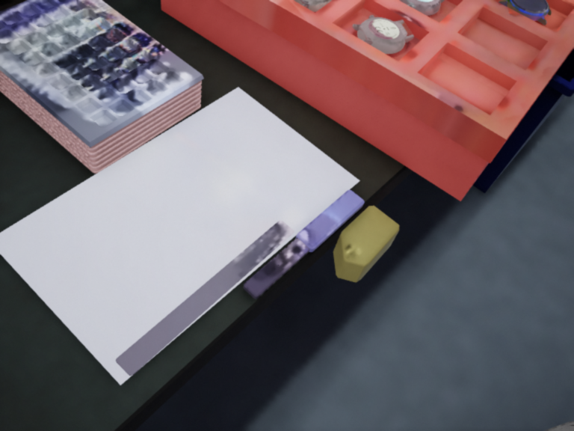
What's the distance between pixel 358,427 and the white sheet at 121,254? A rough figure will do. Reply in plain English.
The straight-line distance between pixel 358,427 and the white sheet at 121,254 is 0.9 metres.

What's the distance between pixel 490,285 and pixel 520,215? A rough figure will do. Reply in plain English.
The straight-line distance between pixel 490,285 and pixel 520,215 is 0.3 metres.

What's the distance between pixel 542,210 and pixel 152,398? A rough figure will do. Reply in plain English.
The straight-line distance between pixel 542,210 and pixel 152,398 is 1.5 metres.

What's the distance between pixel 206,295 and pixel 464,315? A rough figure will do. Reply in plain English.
The straight-line distance between pixel 206,295 and pixel 464,315 is 1.1 metres.

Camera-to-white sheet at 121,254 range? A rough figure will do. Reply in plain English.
The distance between the camera and the white sheet at 121,254 comes out to 0.4 metres.

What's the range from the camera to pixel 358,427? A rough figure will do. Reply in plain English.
Pixel 358,427 lies at roughly 1.1 metres from the camera.

